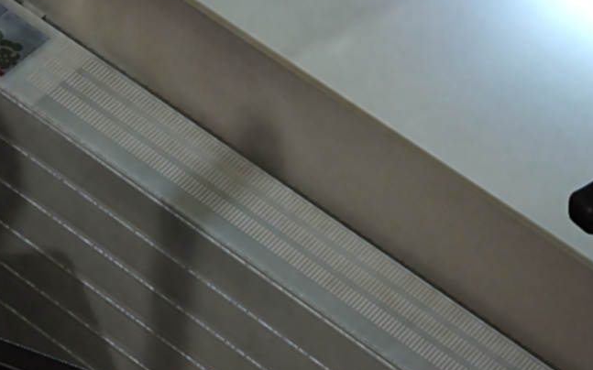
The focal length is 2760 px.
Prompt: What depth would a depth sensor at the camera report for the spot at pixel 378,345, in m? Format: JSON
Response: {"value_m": 2.72}

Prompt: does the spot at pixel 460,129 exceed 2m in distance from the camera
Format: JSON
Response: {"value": true}

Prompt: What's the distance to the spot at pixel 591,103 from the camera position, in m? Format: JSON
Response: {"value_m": 2.73}

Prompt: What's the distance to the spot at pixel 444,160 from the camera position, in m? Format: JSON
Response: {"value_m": 2.67}

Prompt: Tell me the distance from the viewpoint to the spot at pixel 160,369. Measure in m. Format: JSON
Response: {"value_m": 3.03}

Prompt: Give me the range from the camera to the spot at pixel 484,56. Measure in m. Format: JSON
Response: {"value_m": 2.76}

